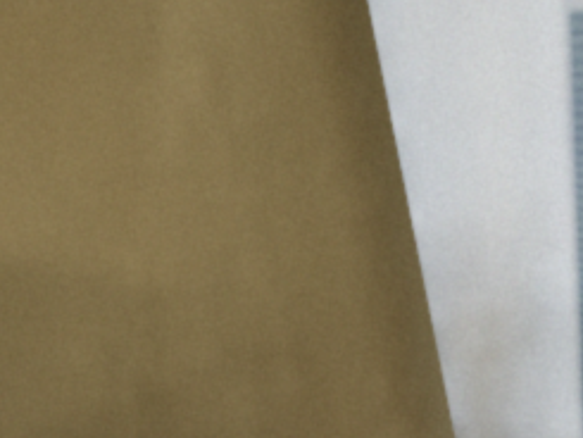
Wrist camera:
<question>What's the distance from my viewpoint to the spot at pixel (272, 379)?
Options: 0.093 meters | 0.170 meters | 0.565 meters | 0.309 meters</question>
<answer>0.093 meters</answer>
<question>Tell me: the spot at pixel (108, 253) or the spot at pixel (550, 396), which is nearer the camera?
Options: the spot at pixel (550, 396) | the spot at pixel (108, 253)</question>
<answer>the spot at pixel (108, 253)</answer>
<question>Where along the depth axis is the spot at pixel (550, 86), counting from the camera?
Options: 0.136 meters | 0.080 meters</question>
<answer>0.080 meters</answer>
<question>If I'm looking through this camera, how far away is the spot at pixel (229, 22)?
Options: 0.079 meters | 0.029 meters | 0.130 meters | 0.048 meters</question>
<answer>0.079 meters</answer>
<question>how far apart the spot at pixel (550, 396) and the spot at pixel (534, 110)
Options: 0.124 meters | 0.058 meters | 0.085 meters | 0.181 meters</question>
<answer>0.058 meters</answer>
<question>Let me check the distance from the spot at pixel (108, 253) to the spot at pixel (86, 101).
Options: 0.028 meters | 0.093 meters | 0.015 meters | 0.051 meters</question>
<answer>0.015 meters</answer>
